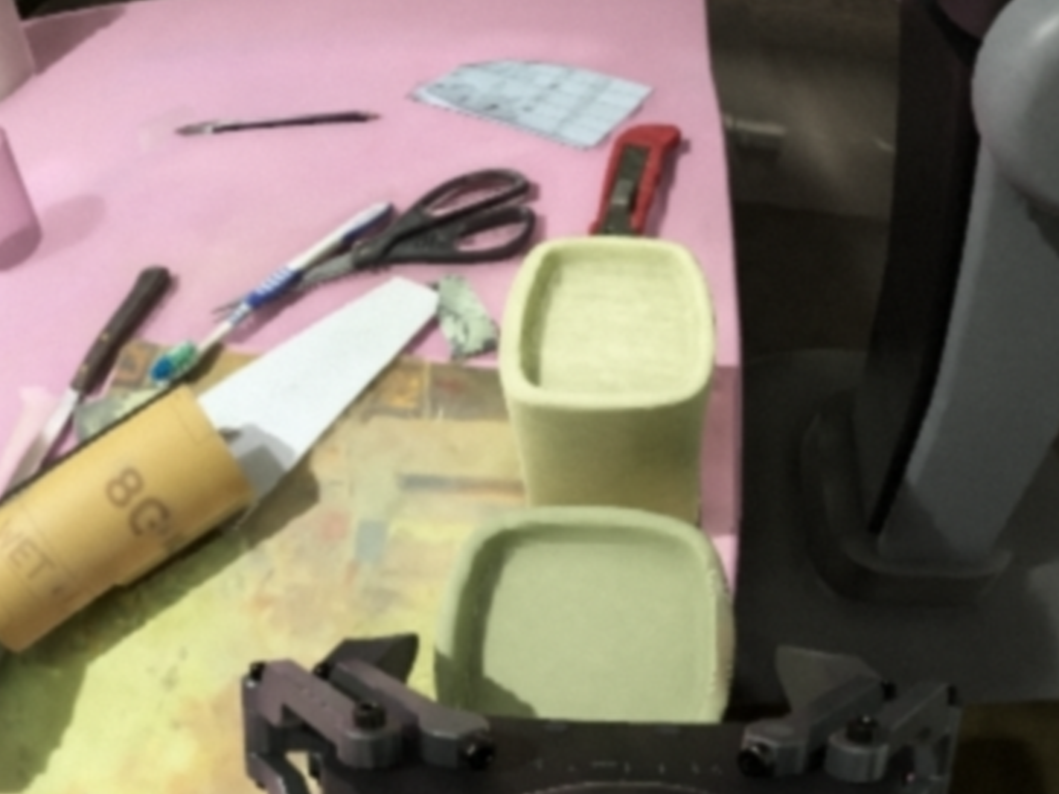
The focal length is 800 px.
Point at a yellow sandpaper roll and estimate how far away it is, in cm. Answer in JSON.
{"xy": [120, 519], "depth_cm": 29.6}
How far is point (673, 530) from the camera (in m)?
0.232
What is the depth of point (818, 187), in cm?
163.1
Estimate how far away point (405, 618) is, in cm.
31.5
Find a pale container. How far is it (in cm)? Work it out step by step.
Pixel: (632, 379)
Opposite edges: (500, 364), (712, 386)
Apparent span = sqrt((712 - 500)^2 + (386 - 364)^2) = 213 px
Physical span: about 7.4 cm
Depth = focal length * physical span / apparent span = 800 * 7.4 / 213 = 27.8 cm
